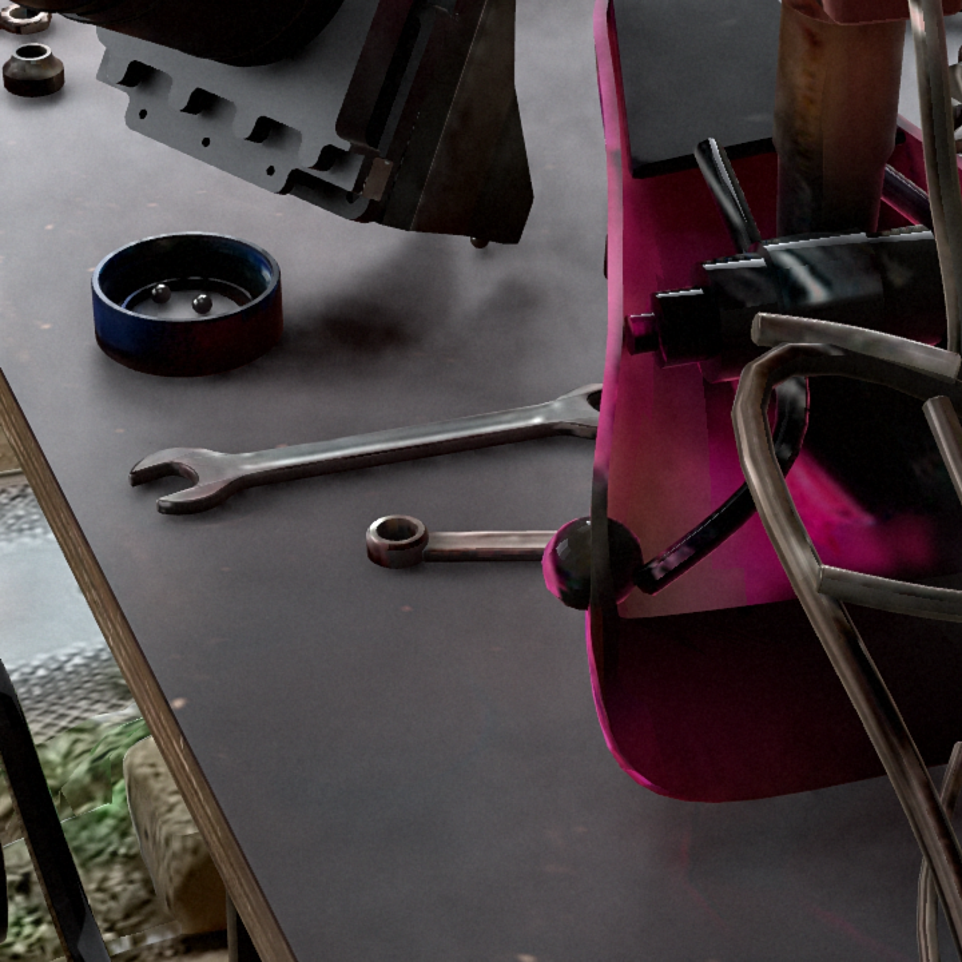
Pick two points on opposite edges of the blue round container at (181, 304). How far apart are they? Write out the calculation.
True span ≈ 4.2 cm
Edge pixels: (93, 311), (281, 297)
Span in the image = sqrt((281 - 93)^2 + (311 - 297)^2) = 189 px
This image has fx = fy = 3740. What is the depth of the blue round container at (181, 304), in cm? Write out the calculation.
Distance = focal length * true span / span in the image = 3740 * 4.2 / 189 = 83.1 cm
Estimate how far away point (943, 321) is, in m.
0.720
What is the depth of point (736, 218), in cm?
73.2
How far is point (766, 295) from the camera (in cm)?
70.9
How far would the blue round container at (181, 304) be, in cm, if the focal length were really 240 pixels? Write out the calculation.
Distance = focal length * true span / span in the image = 240 * 4.2 / 189 = 5.3 cm
